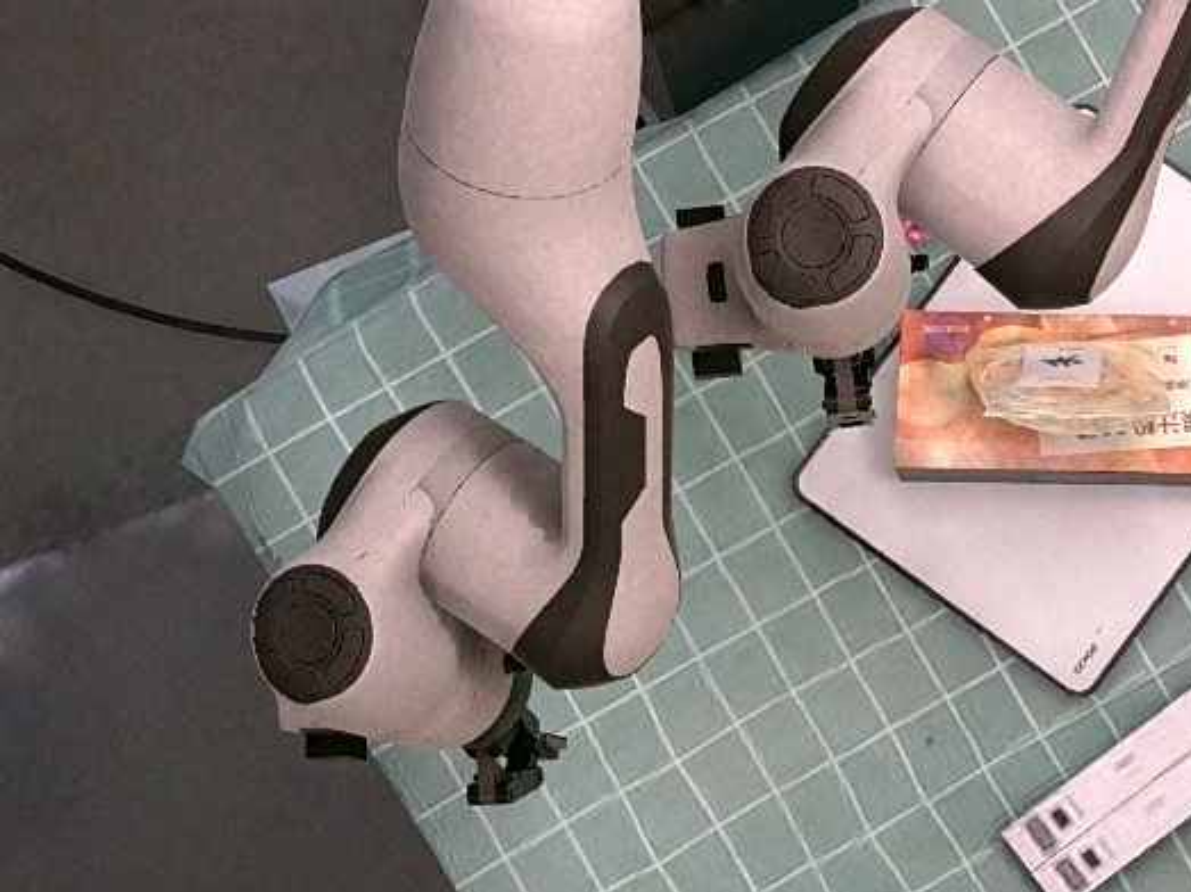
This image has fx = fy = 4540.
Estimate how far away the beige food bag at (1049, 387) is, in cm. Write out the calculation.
Real size: about 11.0 cm
Edges: (974, 387), (1165, 387)
Size in the image = 1165 - 974 = 191 px
Depth = focal length * real size / size in the image = 4540 * 11.0 / 191 = 261.5 cm
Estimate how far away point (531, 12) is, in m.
2.079
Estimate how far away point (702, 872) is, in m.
2.714
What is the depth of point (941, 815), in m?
2.714
